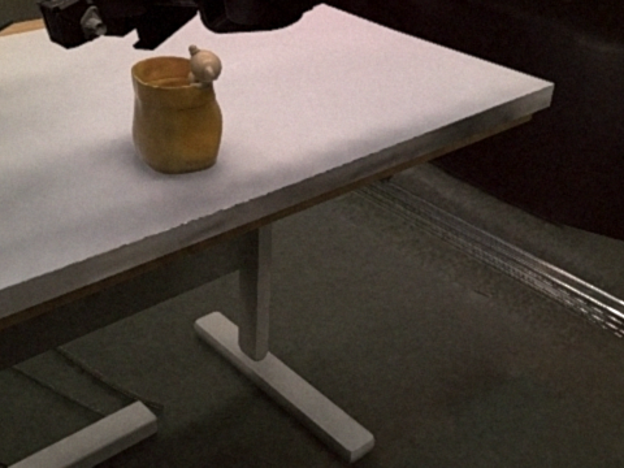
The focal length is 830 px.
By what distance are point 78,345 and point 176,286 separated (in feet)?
1.160

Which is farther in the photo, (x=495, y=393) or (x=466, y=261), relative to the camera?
(x=466, y=261)

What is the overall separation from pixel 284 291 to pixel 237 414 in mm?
379

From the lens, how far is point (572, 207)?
6.665 ft

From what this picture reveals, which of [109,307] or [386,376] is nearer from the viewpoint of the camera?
[109,307]

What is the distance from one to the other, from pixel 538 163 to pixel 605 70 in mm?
276

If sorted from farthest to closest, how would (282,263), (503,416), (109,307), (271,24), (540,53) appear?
(540,53), (282,263), (503,416), (109,307), (271,24)

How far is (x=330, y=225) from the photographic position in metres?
2.004

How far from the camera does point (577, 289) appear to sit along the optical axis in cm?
173.7

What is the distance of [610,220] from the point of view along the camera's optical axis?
78.73 inches

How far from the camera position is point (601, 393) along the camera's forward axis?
1537 millimetres

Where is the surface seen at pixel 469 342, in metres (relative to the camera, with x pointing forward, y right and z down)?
(1.644, 0.309, 0.213)

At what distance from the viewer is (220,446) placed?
1368 millimetres

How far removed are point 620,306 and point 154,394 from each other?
93.7 centimetres

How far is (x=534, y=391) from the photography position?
5.018ft

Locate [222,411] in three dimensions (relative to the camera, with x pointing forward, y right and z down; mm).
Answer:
(1438, -154, 307)

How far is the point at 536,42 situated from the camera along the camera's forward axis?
6.507ft
